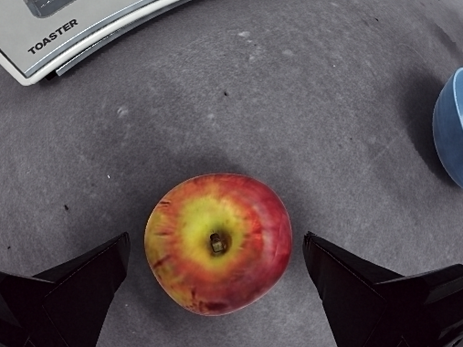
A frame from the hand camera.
<question>Find the gripper displacement, left-right and up-down in the camera view, that aligns it with the spot at x=383, y=189. (in m)</question>
<answer>Right 0.128 m; up 0.007 m.</answer>
<question>What is the projected distance from the fingertips to the spot at x=383, y=189 along the approach direction? (in m)</question>
<answer>Roughly 0.044 m.</answer>
<question>Is the spot at x=258, y=70 positioned less than 0.06 m from the arm's fingertips?</question>
<answer>No.</answer>
